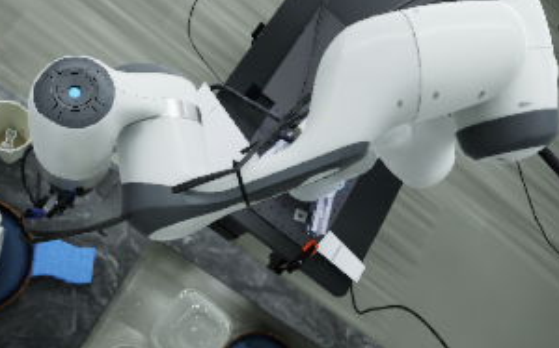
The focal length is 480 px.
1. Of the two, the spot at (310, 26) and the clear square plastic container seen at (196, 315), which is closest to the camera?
the clear square plastic container seen at (196, 315)
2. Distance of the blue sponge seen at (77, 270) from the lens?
approximately 32.9 inches
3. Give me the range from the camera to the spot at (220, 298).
approximately 43.5 inches
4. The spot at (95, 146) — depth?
approximately 17.3 inches
